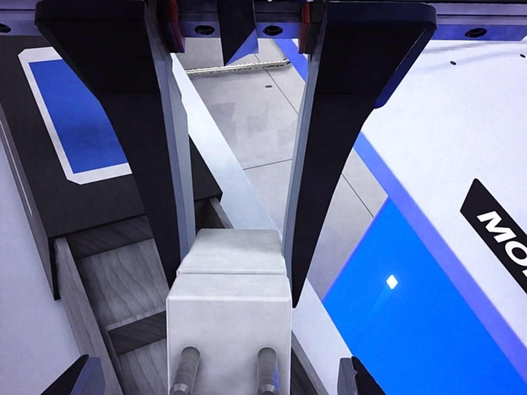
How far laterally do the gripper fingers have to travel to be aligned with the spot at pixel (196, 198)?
2.0 cm left
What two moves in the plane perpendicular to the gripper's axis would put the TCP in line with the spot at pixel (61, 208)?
6.9 cm left, 1.8 cm down
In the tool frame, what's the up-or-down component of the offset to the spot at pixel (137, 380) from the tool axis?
7.9 cm down
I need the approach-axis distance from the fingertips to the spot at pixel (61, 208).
about 9.6 cm
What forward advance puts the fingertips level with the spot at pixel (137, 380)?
about 6.7 cm
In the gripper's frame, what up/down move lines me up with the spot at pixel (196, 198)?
2.5 cm down
